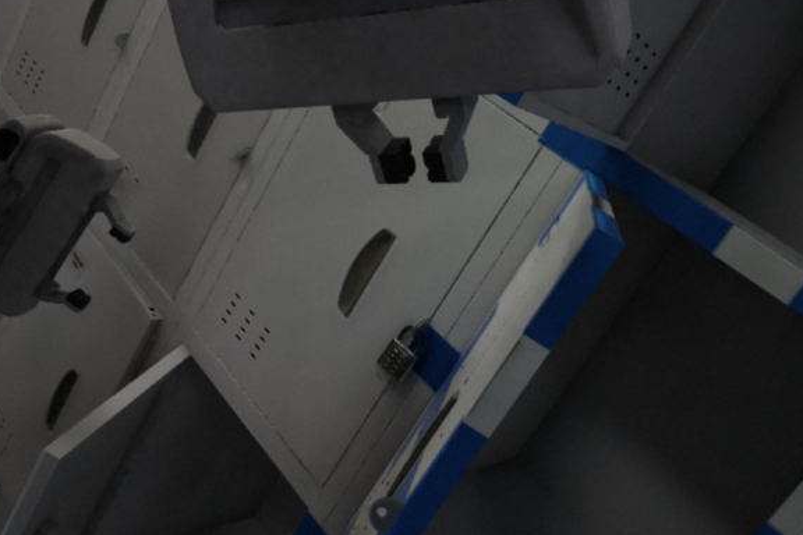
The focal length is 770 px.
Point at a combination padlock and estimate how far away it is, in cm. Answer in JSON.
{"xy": [398, 362], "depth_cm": 80.1}
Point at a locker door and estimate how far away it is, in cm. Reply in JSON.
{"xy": [517, 336], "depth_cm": 46.6}
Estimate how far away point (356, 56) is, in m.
0.33
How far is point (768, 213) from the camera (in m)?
1.01
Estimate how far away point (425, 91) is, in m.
0.32
